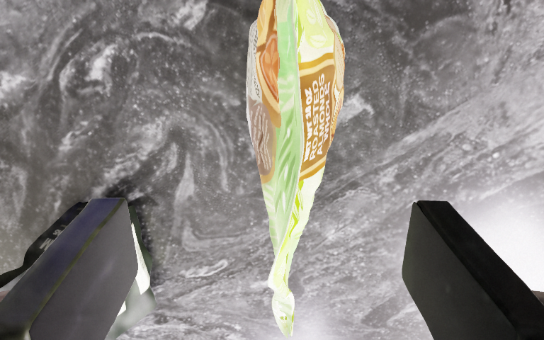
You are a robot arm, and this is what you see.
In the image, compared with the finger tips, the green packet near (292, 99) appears higher.
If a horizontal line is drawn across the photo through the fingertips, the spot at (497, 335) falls below it.
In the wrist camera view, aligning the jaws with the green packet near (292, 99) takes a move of 0.7 centimetres to the right and 2.3 centimetres up.
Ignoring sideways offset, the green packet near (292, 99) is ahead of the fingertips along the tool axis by 3.3 centimetres.
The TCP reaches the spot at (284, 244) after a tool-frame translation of 0.5 centimetres to the right, 2.3 centimetres down and 2.4 centimetres forward.
